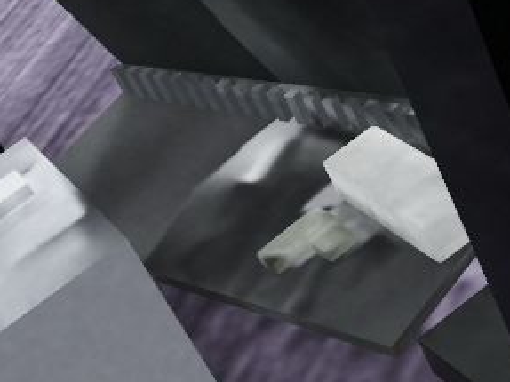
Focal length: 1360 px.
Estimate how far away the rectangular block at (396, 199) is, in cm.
89.0
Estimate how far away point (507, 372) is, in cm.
74.1
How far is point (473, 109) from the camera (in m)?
0.539
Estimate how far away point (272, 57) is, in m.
1.023
